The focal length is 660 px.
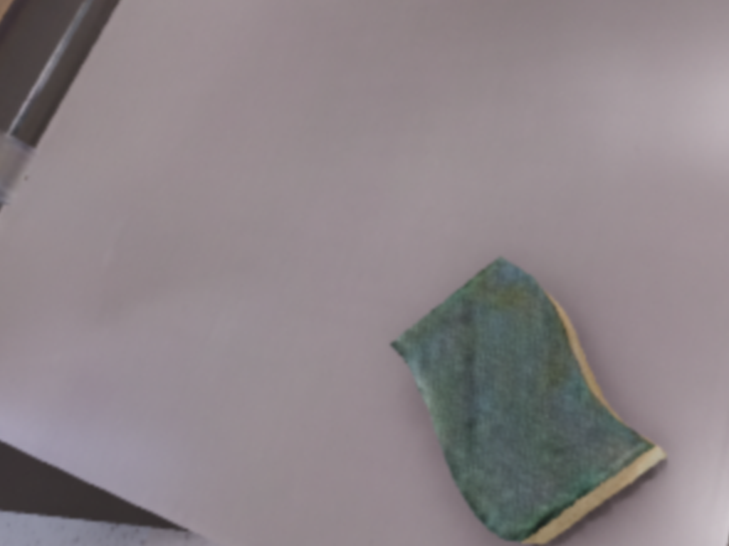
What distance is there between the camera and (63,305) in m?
0.537

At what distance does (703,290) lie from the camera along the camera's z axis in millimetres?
258

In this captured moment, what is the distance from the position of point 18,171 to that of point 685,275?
1.900ft

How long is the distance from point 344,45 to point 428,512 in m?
0.323

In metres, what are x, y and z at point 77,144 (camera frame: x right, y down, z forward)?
(-0.230, -0.106, 0.632)

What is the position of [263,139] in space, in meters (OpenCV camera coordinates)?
(-0.063, -0.090, 0.485)

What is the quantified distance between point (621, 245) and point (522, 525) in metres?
0.133

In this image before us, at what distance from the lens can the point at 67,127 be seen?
0.656 metres

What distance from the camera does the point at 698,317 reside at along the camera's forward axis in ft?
0.834

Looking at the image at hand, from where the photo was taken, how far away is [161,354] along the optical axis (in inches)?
17.68

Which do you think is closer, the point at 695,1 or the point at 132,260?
the point at 695,1

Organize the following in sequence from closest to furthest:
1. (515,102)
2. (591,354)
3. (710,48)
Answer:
1. (591,354)
2. (710,48)
3. (515,102)

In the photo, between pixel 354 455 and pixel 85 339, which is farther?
pixel 85 339

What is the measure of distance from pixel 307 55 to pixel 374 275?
20.3 centimetres

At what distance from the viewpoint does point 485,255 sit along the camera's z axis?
33.3 cm

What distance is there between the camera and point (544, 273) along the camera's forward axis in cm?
30.8

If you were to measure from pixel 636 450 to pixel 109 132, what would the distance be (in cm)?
52.0

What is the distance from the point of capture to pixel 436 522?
28.9 cm

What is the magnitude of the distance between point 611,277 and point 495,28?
0.189 meters

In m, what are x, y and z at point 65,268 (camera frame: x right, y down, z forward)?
(-0.213, -0.002, 0.557)

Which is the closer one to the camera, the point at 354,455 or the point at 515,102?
the point at 354,455

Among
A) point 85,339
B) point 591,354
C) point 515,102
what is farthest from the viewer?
point 85,339

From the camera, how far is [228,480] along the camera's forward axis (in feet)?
1.221
